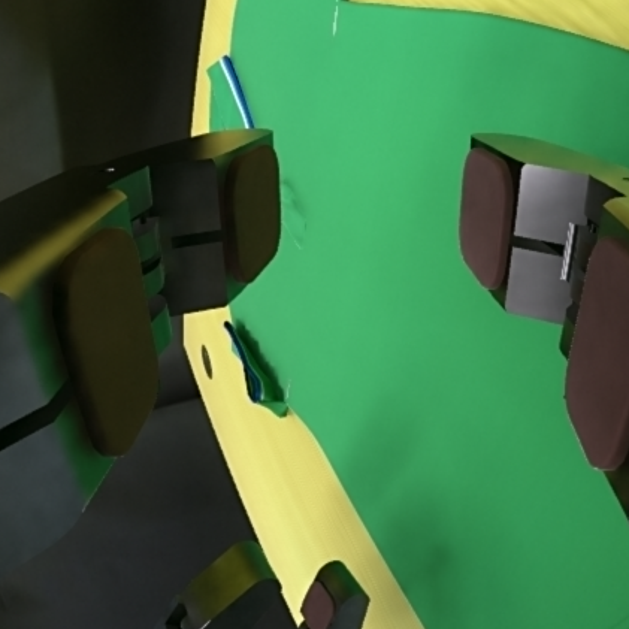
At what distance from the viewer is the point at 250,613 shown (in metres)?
0.262

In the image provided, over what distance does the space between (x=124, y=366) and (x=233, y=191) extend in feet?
0.165

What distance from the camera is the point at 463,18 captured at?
0.220 metres

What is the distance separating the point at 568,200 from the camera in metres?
0.097

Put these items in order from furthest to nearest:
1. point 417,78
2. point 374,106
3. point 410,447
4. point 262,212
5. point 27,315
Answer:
point 410,447 → point 374,106 → point 417,78 → point 262,212 → point 27,315

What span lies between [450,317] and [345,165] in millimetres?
128

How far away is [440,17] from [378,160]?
0.095 m

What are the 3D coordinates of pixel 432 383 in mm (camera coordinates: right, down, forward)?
(66, 39, 303)

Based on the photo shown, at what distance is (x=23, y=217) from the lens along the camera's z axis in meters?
0.071

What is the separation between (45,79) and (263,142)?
23.54 inches

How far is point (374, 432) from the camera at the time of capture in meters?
0.383

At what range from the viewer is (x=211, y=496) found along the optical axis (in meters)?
1.113

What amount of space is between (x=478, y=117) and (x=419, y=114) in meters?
0.045

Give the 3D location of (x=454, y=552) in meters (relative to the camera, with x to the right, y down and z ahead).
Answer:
(0.086, 0.148, 0.312)

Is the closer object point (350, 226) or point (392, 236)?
point (392, 236)

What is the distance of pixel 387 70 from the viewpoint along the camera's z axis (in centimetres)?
28.2

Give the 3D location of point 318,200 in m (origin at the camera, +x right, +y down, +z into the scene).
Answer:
(0.002, -0.081, 0.389)

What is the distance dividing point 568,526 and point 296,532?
47.9 cm

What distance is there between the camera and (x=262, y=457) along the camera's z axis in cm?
70.6

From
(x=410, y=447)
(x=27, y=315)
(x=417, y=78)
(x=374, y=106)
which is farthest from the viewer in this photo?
(x=410, y=447)

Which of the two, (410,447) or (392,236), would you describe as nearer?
(392,236)

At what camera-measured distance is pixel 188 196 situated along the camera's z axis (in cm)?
10.8

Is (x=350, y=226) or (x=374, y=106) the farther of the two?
(x=350, y=226)
